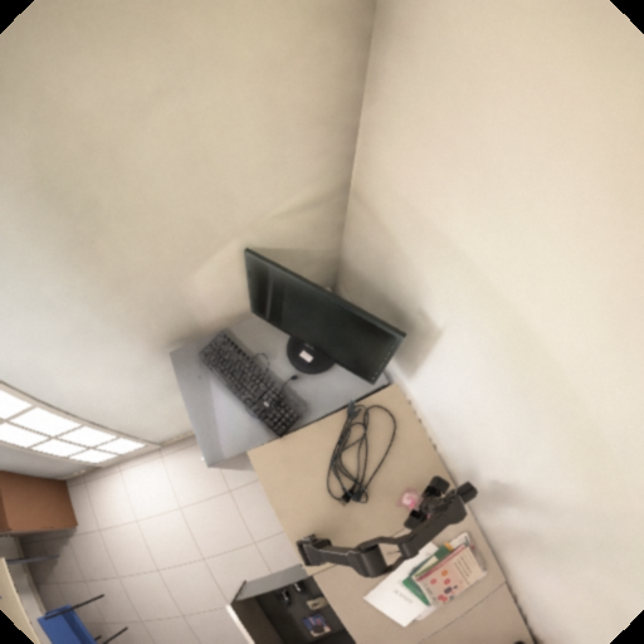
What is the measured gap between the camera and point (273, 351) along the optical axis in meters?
1.103

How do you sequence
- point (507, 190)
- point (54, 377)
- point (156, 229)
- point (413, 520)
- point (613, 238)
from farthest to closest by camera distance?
point (54, 377)
point (413, 520)
point (156, 229)
point (507, 190)
point (613, 238)

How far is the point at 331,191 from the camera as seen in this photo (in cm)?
82.5

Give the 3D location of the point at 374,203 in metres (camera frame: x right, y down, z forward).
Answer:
(0.143, -0.326, 0.765)

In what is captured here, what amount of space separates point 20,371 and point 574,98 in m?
1.587

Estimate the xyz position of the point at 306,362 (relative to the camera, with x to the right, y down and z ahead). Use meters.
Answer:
(-0.057, 0.149, 1.077)

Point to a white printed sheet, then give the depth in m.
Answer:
[396,596], 0.669 m

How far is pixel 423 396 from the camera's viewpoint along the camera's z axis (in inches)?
36.28

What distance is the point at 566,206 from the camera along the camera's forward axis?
0.978 ft

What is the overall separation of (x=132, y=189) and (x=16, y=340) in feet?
2.178

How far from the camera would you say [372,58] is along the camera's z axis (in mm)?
480

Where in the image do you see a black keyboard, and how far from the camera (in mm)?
(238, 377), 1015 mm

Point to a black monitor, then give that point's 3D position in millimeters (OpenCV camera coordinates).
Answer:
(310,327), at (-38, 18, 938)

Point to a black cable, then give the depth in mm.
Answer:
[349, 492], 815 mm

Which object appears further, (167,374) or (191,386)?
(167,374)

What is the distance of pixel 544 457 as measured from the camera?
47.4cm

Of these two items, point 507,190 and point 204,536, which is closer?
point 507,190

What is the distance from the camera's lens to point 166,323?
3.132 feet

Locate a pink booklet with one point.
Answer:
[459,571]

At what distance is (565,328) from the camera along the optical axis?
37.1 cm

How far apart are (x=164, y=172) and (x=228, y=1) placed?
0.388 m

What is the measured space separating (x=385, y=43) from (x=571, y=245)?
54.1 centimetres
